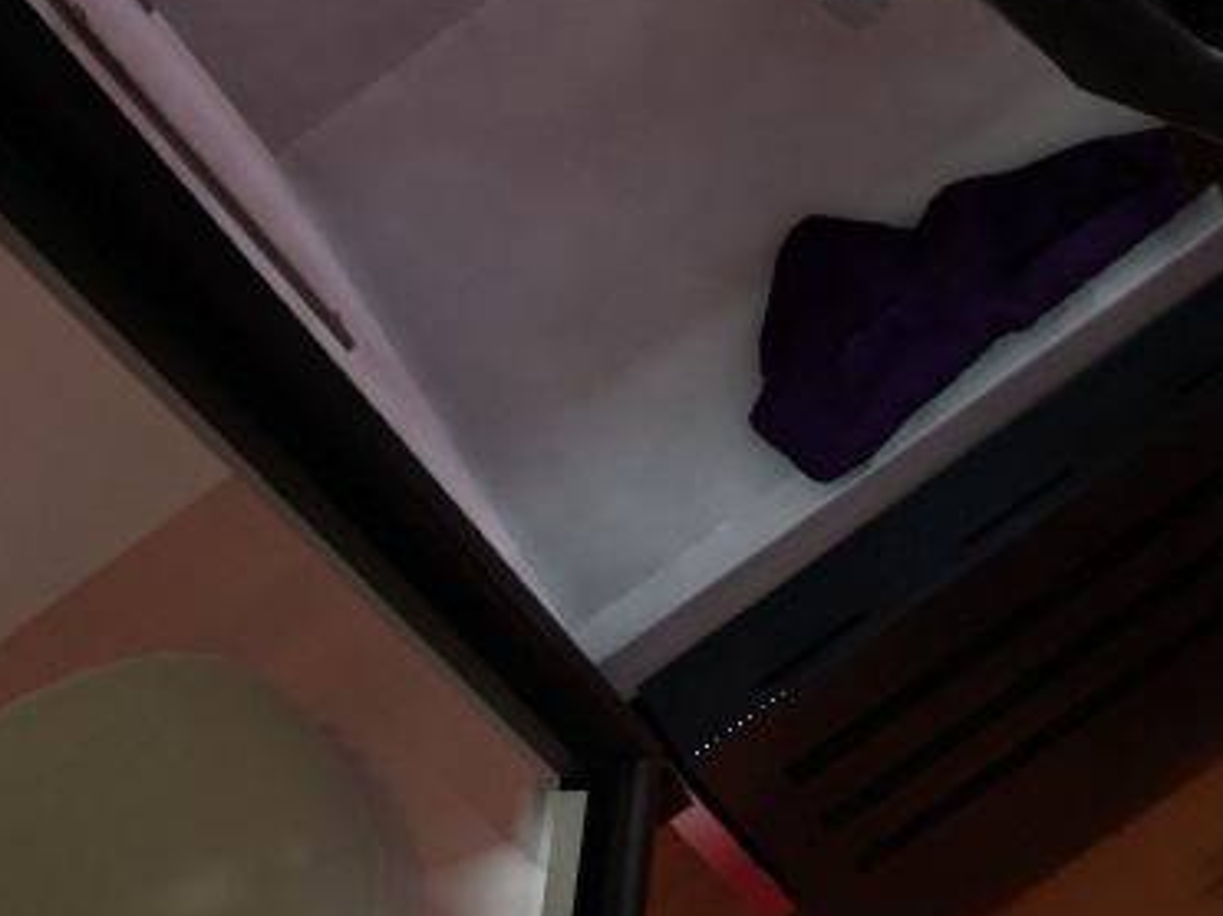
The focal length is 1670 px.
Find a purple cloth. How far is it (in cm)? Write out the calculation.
Location: (881, 314)
Edges: (751, 406), (1083, 141)
Size in the image = sqrt((1083 - 751)^2 + (406 - 141)^2) = 425 px
Actual size ≈ 19.4 cm
Distance = focal length * actual size / size in the image = 1670 * 19.4 / 425 = 76.2 cm
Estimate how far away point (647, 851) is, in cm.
68.6
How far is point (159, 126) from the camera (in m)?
0.579
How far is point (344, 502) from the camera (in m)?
0.531
